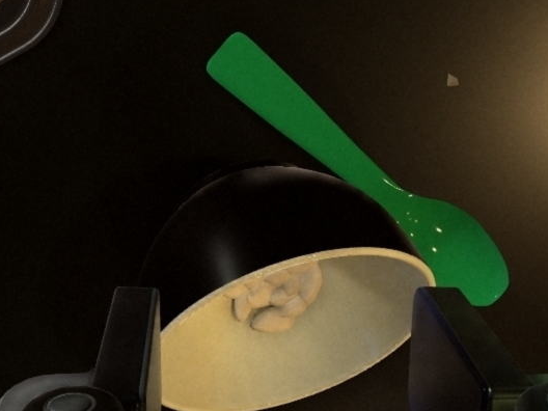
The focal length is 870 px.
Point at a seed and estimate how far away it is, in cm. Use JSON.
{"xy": [312, 277], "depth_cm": 36.4}
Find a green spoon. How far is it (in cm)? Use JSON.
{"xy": [249, 79], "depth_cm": 36.1}
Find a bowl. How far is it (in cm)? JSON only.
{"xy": [199, 374], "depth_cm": 35.2}
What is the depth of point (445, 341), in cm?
12.3
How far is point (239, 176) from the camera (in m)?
0.311
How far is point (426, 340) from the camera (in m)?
0.133
